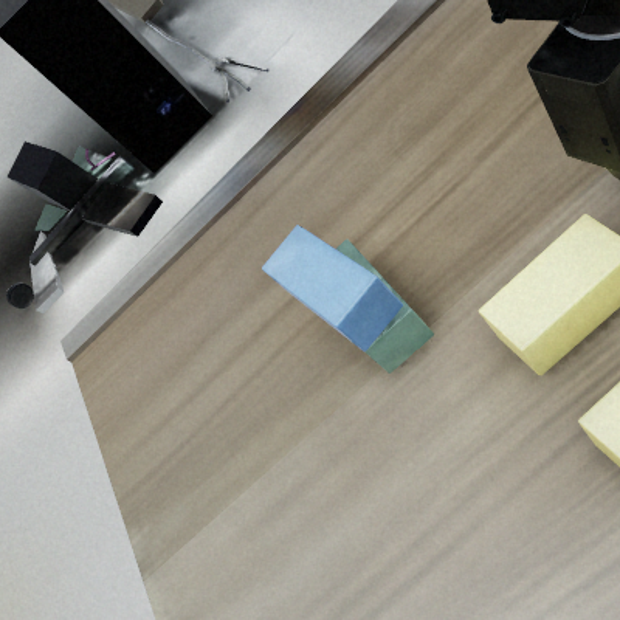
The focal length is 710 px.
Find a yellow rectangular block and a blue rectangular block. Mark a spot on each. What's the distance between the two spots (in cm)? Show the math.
Yellow rectangular block: at (551, 312), depth ≈ 28.4 cm
Blue rectangular block: at (355, 292), depth ≈ 30.9 cm
Gap across the image ≈ 7.6 cm
Depth gap = 30.9 − 28.4 = 2.5 cm
Straight-line distance = √(gap across the image² + depth gap²) = √(7.6² + 2.5²) = 8.0 cm
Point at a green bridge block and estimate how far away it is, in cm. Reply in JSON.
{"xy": [397, 347], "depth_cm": 33.6}
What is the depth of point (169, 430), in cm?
41.3
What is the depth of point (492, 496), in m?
0.293
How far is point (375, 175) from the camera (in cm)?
41.3
